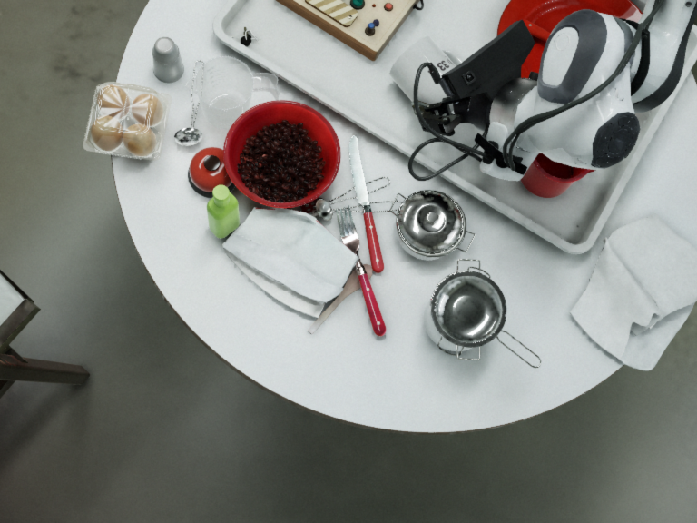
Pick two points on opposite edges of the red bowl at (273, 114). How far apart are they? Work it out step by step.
True span ≈ 16.4 cm
Edge pixels: (223, 153), (341, 153)
Apparent span = 341 - 223 = 118 px
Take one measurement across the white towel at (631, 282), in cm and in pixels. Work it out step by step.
True span ≈ 15.6 cm
Edge pixels: (599, 255), (681, 325)
Apparent span = √((681 - 599)² + (325 - 255)²) = 108 px
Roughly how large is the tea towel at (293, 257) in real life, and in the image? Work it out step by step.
True span ≈ 16.7 cm
Edge pixels: (246, 218), (337, 295)
Apparent span = √((337 - 246)² + (295 - 218)²) = 119 px
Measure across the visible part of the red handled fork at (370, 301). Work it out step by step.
True span ≈ 11.0 cm
Edge pixels: (357, 262), (382, 335)
Apparent span = √((382 - 357)² + (335 - 262)²) = 77 px
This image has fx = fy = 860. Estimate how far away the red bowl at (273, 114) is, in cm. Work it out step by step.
Depth = focal length · true span / apparent span = 860 · 16.4 / 118 = 119.5 cm
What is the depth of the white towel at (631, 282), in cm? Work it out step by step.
Depth = focal length · true span / apparent span = 860 · 15.6 / 108 = 124.2 cm
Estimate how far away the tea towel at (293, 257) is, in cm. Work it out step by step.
Depth = focal length · true span / apparent span = 860 · 16.7 / 119 = 120.7 cm
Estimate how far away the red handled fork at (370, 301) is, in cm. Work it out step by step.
Depth = focal length · true span / apparent span = 860 · 11.0 / 77 = 122.9 cm
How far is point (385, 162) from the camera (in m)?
1.265
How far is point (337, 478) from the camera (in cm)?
184.3
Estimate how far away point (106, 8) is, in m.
2.131
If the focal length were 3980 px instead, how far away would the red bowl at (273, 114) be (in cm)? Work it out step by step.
Depth = focal length · true span / apparent span = 3980 · 16.4 / 118 = 553.2 cm
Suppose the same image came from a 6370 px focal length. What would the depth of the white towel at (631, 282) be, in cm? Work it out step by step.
Depth = focal length · true span / apparent span = 6370 · 15.6 / 108 = 920.1 cm
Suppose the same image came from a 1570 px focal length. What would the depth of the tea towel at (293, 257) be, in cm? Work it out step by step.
Depth = focal length · true span / apparent span = 1570 · 16.7 / 119 = 220.3 cm
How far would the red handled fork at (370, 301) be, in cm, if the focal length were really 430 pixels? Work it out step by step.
Depth = focal length · true span / apparent span = 430 · 11.0 / 77 = 61.4 cm
